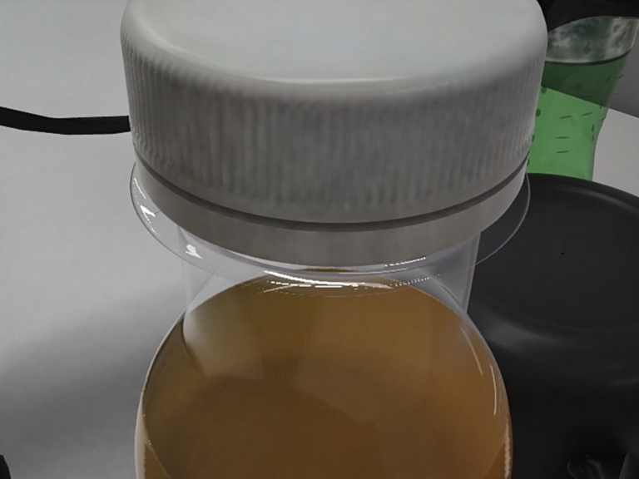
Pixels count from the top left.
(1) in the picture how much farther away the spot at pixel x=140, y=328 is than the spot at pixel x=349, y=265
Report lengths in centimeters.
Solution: 24.2 cm, approximately.
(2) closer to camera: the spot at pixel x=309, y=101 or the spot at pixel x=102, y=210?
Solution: The spot at pixel x=309, y=101.
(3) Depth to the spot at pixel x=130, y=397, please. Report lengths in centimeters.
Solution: Depth: 27.3 cm.
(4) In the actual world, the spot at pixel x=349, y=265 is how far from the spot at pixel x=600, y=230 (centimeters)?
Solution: ~16.2 cm
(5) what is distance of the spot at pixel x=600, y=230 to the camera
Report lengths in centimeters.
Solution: Looks like 20.4 cm.
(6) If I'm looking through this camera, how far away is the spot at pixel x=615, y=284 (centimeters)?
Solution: I'd say 18.6 cm.
